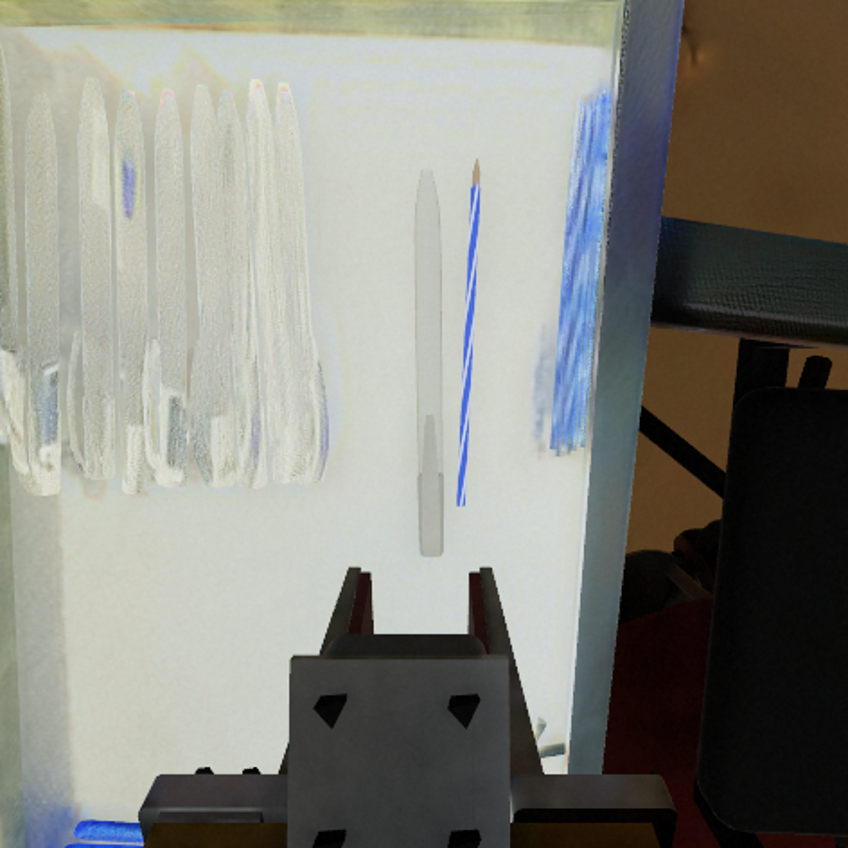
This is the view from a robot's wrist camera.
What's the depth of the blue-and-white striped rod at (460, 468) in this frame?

about 20.8 cm

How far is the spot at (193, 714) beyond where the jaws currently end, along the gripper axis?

about 2.8 cm

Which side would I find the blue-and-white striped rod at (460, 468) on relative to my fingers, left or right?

right

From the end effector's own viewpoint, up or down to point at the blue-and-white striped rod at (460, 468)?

up

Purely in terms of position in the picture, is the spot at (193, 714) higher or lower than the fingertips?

lower

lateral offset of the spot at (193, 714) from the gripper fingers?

8.5 cm to the left

